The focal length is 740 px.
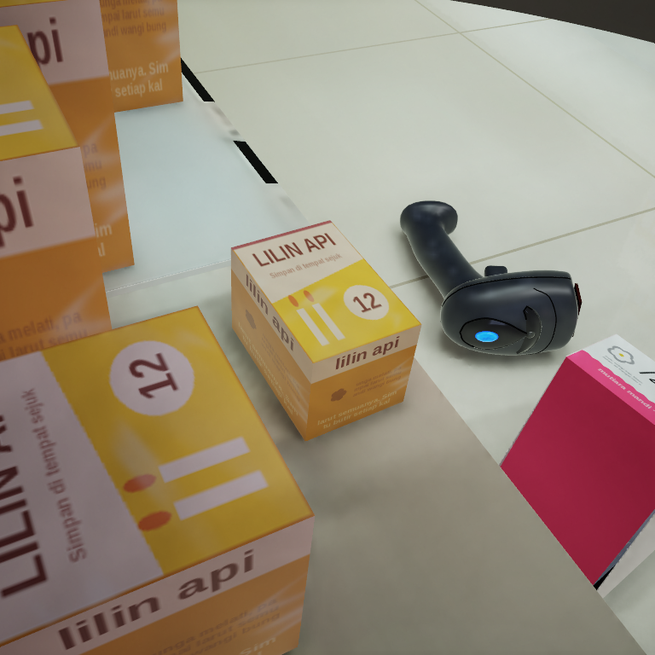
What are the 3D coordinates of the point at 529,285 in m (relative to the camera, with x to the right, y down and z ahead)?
(0.143, -0.030, 0.527)

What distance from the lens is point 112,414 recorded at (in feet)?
0.775

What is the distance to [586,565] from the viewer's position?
0.399 m

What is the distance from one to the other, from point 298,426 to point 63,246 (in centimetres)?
14.3

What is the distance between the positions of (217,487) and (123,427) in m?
0.037

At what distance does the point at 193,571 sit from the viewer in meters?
0.204

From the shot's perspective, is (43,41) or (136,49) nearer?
(43,41)

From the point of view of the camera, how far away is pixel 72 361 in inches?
9.85

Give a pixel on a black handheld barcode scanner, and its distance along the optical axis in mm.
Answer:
(529, 307), 525 mm

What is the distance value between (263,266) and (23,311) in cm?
11.8

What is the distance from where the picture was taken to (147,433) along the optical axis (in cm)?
23.2

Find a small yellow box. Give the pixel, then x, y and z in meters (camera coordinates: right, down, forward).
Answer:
[315,355], at (-0.005, 0.012, 0.317)

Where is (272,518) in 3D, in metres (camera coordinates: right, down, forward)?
(-0.016, 0.055, 0.215)

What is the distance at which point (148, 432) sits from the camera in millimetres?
232

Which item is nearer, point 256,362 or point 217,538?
point 217,538

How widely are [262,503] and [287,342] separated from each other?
123 millimetres

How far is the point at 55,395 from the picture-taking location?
0.240m

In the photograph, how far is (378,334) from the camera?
0.329 metres
